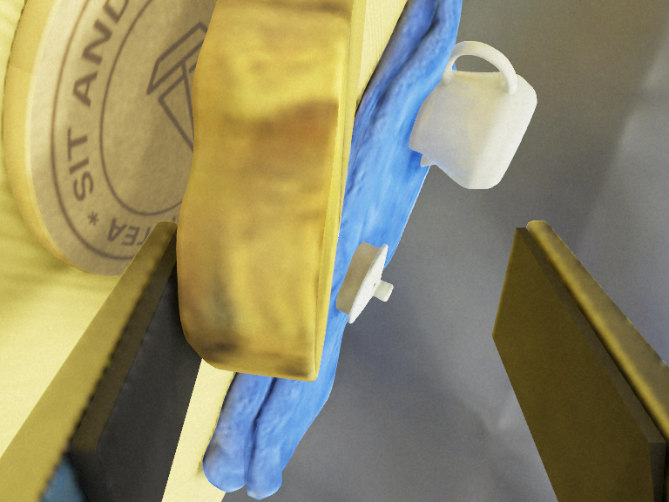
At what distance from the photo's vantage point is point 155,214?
0.139m

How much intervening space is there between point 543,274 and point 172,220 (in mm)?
103

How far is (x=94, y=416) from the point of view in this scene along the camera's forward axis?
6.3cm

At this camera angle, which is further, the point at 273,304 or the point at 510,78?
the point at 510,78

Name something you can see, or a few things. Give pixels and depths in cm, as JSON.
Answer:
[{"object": "brown toast slice", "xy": [273, 313], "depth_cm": 8.8}, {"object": "white teapot lid", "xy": [366, 281], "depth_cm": 34.5}]

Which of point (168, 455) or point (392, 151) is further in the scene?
point (392, 151)

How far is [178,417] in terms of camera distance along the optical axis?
9.2 centimetres

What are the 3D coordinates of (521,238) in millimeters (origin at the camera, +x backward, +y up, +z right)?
(-100, 2, 36)

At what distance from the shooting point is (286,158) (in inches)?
3.40

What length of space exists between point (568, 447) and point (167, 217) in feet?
0.370

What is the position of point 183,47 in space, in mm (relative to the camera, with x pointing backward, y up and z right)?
(-119, 47, -35)

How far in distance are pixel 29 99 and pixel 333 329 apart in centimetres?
33.3

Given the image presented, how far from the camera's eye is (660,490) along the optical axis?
0.062 metres

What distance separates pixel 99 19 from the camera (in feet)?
0.303

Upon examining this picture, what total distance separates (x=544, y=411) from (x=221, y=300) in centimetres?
5.8

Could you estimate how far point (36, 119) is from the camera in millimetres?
89

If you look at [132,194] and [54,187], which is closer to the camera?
[54,187]

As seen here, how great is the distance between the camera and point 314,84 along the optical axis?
82 mm
